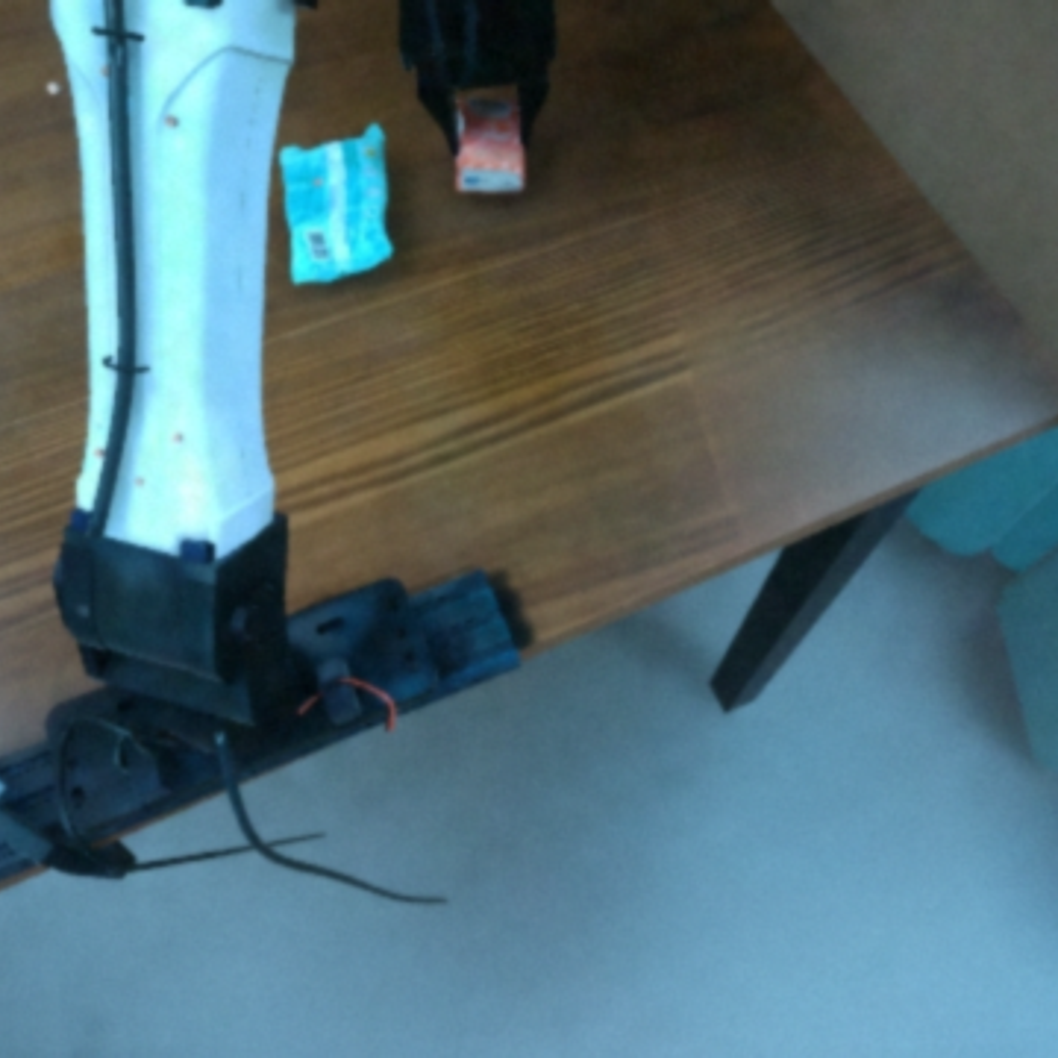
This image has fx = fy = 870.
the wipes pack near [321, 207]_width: 7.5 cm
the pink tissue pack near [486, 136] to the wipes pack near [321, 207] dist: 13.2 cm
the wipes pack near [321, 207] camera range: 63.4 cm
